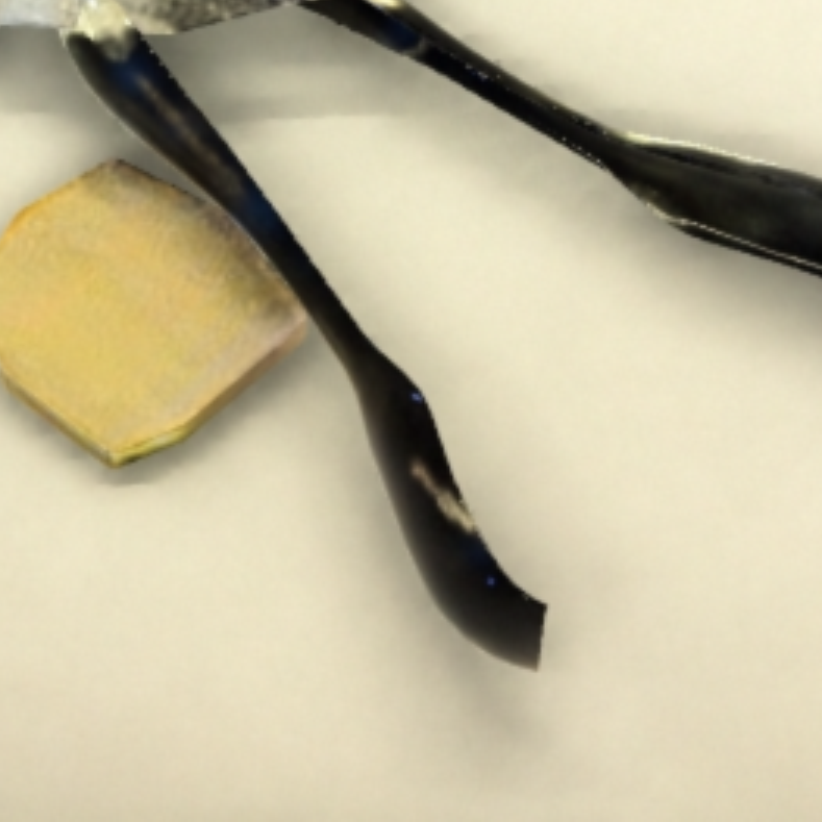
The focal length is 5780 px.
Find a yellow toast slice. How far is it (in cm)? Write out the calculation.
Pixel: (104, 357)
Endpoints: (34, 201), (213, 415)
Span in pixels = sqrt((213 - 34)**2 + (415 - 201)**2) = 279 px
Real span ~ 7.3 cm
Depth = focal length * real span / span in pixels = 5780 * 7.3 / 279 = 151.2 cm
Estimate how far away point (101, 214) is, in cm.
144.7
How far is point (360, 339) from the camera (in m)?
1.406
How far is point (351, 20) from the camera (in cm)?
147.8
